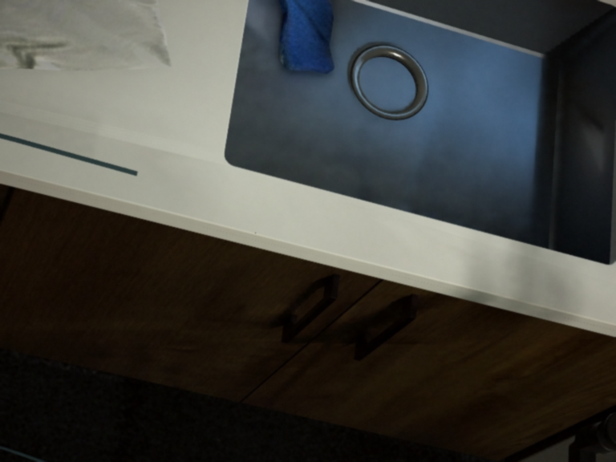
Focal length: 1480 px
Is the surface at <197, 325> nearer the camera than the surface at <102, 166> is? No
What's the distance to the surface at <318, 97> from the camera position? It's 2.05 m away.
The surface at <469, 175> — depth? Estimated at 2.09 m.
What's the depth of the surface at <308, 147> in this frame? It's roughly 2.02 m from the lens.
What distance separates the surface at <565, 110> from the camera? Around 2.17 m.
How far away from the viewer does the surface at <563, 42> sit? It's 2.17 m away.
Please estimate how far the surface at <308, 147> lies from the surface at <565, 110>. I get 0.41 m.
